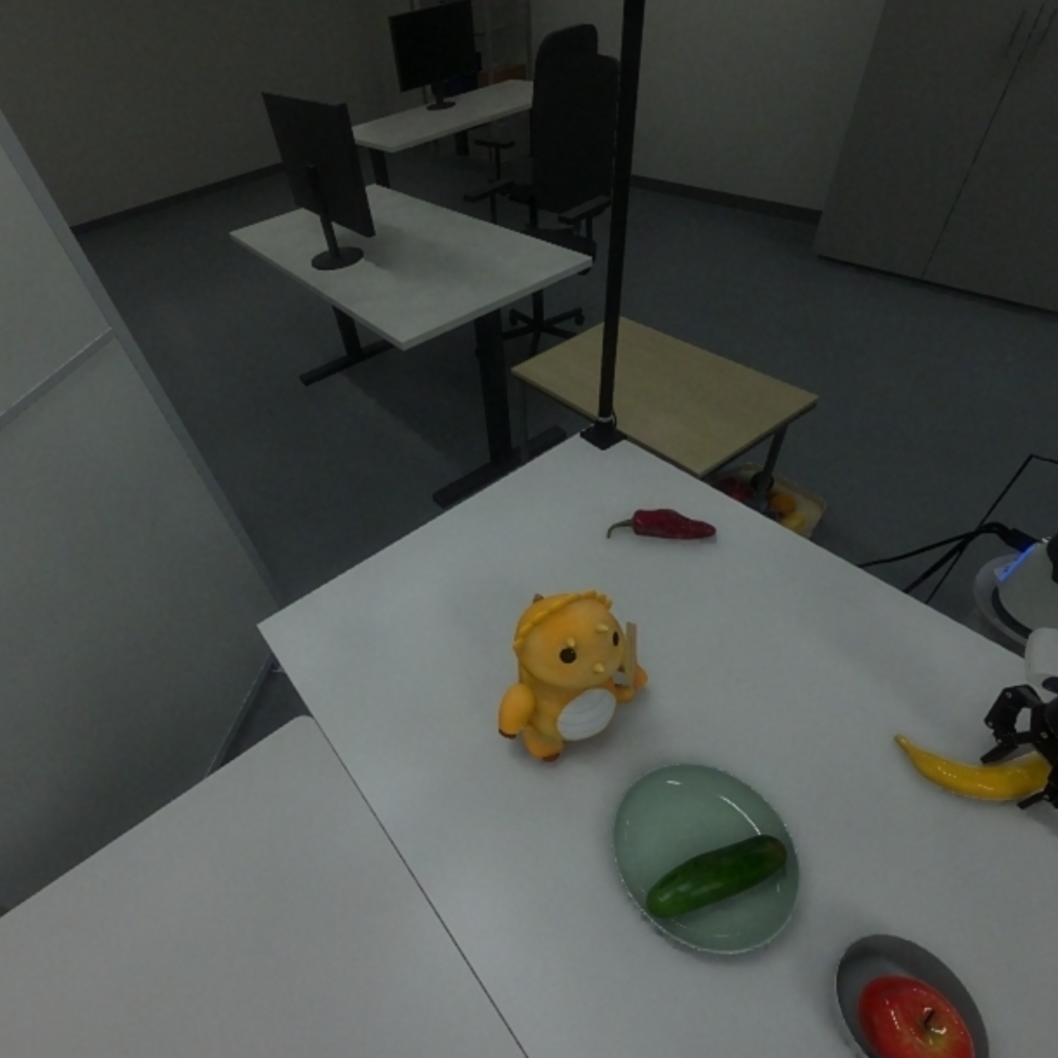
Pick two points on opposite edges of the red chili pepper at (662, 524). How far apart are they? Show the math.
Actual size ≈ 15.8 cm
Edge pixels: (614, 523), (711, 525)
Size in pixels = √((711 − 614)² + (525 − 523)²) = 97 px
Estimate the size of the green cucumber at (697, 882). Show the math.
Actual size ≈ 16.4 cm
Edge pixels: (646, 902), (785, 849)
Size in pixels = √((785 − 646)² + (902 − 849)²) = 149 px
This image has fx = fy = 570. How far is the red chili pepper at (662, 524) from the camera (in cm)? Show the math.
Depth = focal length × actual size / size in pixels = 570 × 15.8 / 97 = 92.8 cm
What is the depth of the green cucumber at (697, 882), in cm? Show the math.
Depth = focal length × actual size / size in pixels = 570 × 16.4 / 149 = 62.7 cm
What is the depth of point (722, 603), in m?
0.891
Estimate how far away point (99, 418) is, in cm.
111.4
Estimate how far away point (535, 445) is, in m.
2.394
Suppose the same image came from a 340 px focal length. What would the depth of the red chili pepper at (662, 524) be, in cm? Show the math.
Depth = focal length × actual size / size in pixels = 340 × 15.8 / 97 = 55.4 cm
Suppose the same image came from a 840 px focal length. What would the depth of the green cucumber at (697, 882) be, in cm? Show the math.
Depth = focal length × actual size / size in pixels = 840 × 16.4 / 149 = 92.5 cm
